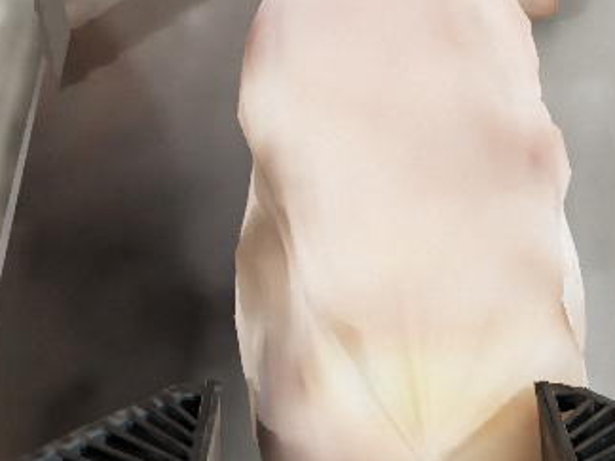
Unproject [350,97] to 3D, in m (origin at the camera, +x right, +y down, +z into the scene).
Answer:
(0.005, -0.016, 0.206)

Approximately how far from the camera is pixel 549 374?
0.629 ft

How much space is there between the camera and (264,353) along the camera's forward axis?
0.616 ft

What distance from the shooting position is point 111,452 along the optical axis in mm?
173

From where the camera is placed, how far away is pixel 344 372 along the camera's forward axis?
185 mm

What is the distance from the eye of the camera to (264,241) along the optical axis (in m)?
0.200

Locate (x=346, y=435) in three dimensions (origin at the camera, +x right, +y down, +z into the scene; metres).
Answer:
(0.004, 0.022, 0.182)

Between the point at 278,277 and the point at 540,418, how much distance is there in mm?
34

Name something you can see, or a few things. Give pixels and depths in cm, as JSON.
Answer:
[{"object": "cut rib", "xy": [435, 241], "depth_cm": 19.7}]

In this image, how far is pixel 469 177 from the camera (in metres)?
0.203

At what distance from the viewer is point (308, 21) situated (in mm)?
212

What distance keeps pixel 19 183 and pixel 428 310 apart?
13.6 cm

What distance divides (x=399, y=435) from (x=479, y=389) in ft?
0.036

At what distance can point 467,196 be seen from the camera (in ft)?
0.663

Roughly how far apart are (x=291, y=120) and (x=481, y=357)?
3.9 cm
